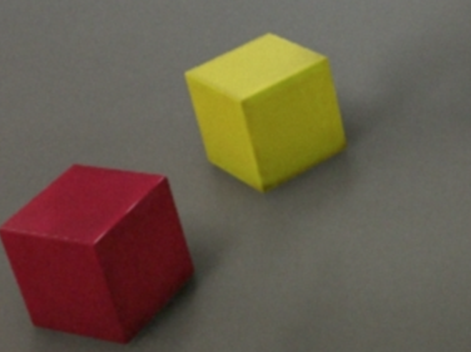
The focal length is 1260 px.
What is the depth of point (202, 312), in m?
0.496
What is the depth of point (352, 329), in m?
0.469
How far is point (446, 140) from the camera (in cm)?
58.0
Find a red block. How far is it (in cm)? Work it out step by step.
Pixel: (77, 254)
Endpoints: (18, 285), (181, 224)
Apparent span = sqrt((181 - 18)**2 + (285 - 224)**2) = 174 px
Real span ~ 6.7 cm
Distance from the camera = focal length * real span / apparent span = 1260 * 6.7 / 174 = 48.5 cm
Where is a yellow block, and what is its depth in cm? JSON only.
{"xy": [253, 98], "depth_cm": 54.9}
